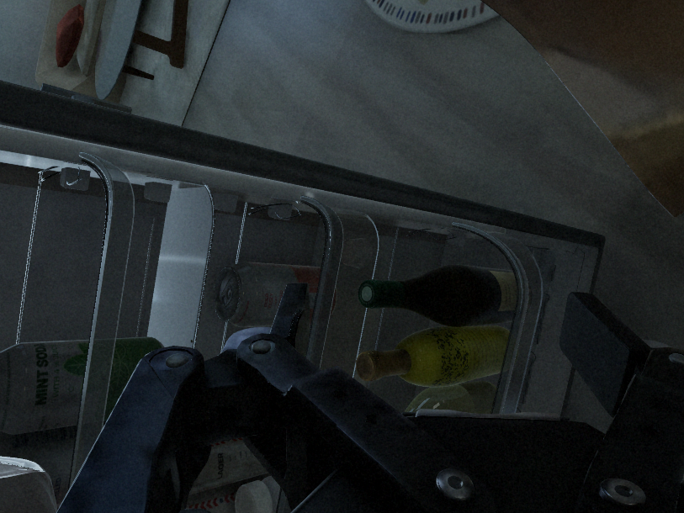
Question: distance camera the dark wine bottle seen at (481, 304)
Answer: 52.6 cm.

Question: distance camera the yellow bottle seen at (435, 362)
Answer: 50.7 cm.

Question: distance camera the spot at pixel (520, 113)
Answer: 134.1 cm.

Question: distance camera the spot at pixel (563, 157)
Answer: 123.7 cm.

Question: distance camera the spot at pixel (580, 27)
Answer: 64.4 cm.

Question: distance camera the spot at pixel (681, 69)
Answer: 54.8 cm.

